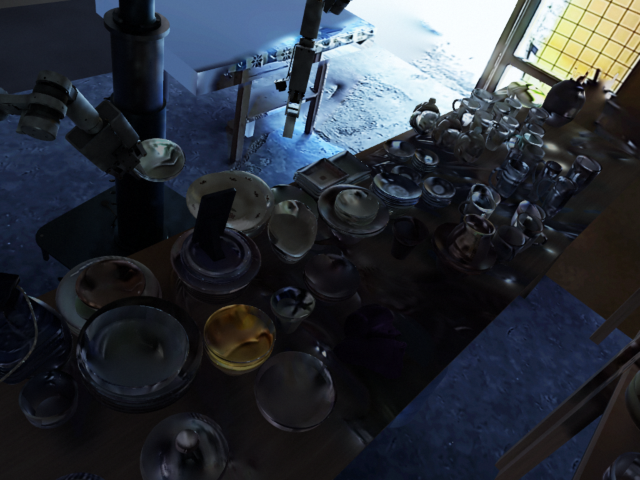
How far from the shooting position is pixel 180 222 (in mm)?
2007

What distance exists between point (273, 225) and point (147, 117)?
1.731 ft

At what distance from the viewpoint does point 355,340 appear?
1.15m

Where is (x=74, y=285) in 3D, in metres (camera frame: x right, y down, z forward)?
(-0.507, 0.093, 1.091)

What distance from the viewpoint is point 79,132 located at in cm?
90.2

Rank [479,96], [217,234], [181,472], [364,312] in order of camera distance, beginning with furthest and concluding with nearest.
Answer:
[479,96], [364,312], [217,234], [181,472]

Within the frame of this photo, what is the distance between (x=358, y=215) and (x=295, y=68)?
15.92 inches

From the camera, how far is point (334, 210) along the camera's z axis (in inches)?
54.74

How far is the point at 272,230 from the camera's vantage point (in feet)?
4.20

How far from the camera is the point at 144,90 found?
4.738 feet

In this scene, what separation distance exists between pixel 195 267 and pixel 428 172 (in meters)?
0.84

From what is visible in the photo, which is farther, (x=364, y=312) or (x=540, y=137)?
(x=540, y=137)

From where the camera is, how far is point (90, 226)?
74.68 inches

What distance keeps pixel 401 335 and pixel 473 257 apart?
268 mm

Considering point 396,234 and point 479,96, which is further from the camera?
point 479,96

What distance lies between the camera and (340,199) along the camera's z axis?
4.576 feet

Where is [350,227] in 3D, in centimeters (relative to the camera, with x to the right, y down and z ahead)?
(7.9, -3.3, 135.4)
